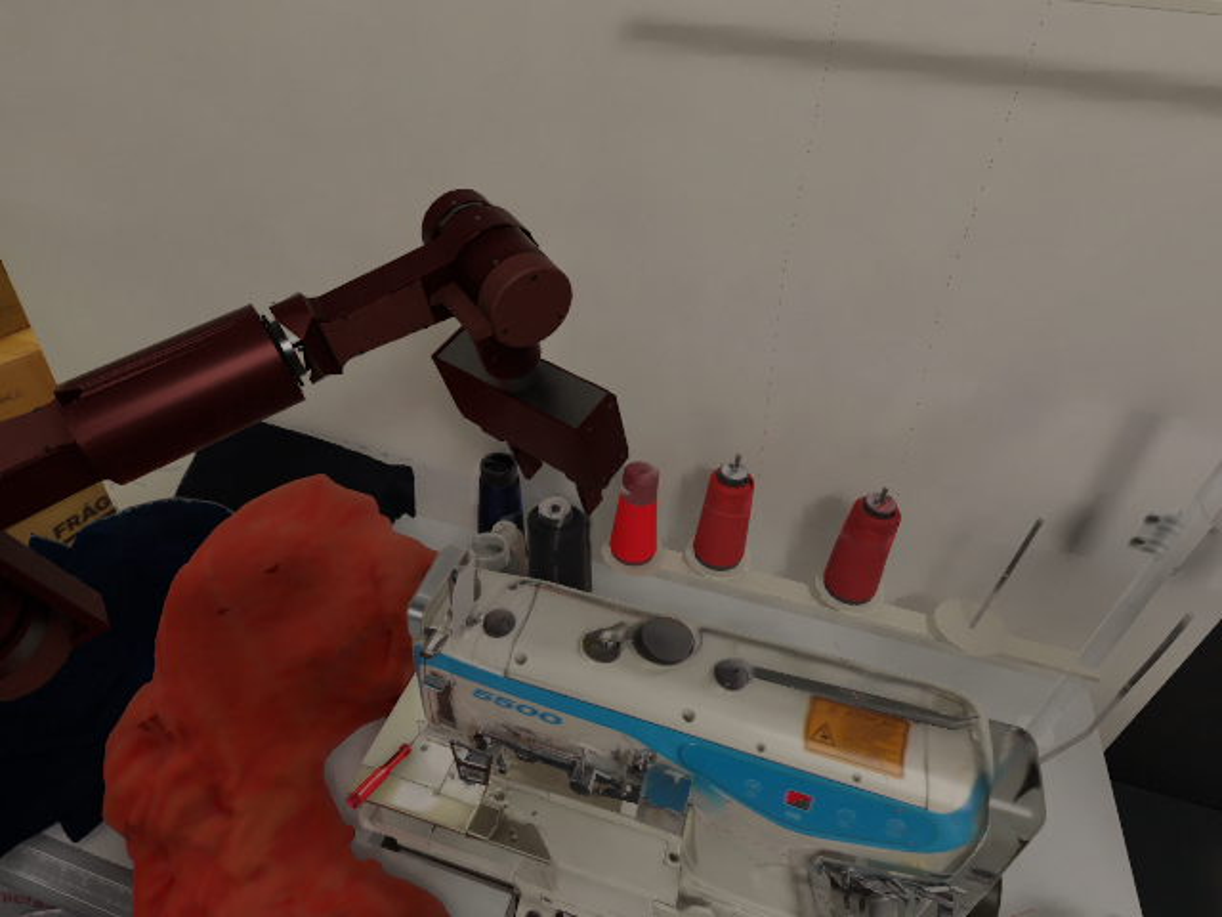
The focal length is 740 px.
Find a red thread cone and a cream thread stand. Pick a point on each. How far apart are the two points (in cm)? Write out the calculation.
Red thread cone: pixel (858, 574), depth ≈ 74.6 cm
Cream thread stand: pixel (974, 639), depth ≈ 75.7 cm
Gap across the image ≈ 14.0 cm
Depth gap = 75.7 - 74.6 = 1.1 cm
Distance = sqrt(gap across the image^2 + depth gap^2) = sqrt(14.0^2 + 1.1^2) = 14.0 cm
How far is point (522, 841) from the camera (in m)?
0.63
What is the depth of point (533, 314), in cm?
42.9
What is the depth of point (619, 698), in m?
0.50
